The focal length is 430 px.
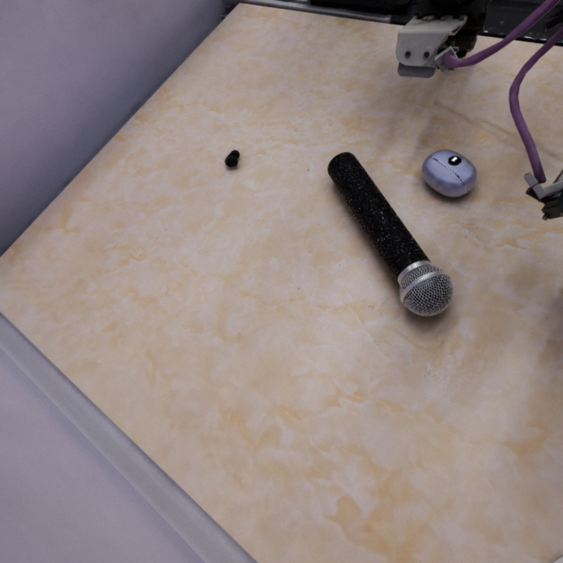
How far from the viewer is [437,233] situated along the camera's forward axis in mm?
485

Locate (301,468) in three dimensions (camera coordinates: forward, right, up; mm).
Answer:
(409, 19, -179)

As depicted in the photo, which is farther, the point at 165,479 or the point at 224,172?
the point at 224,172

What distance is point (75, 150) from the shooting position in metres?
0.770

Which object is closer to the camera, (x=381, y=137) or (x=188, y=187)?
(x=381, y=137)

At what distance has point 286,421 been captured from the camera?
1.424ft

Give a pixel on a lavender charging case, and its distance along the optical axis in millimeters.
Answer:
(441, 176), 488 millimeters

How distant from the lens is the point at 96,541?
0.319 metres

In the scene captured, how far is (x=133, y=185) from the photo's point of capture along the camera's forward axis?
0.674m

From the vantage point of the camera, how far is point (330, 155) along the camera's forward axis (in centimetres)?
58.6

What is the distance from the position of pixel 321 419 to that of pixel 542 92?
1.589ft

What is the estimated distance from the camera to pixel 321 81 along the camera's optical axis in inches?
26.16

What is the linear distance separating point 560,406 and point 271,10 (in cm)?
79.0

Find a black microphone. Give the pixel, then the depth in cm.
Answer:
(420, 275), 41.5 cm

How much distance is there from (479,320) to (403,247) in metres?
0.104

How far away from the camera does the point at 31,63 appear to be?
0.659 m

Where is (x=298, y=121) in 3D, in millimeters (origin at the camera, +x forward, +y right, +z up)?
(636, 26, 239)

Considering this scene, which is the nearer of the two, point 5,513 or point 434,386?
point 5,513
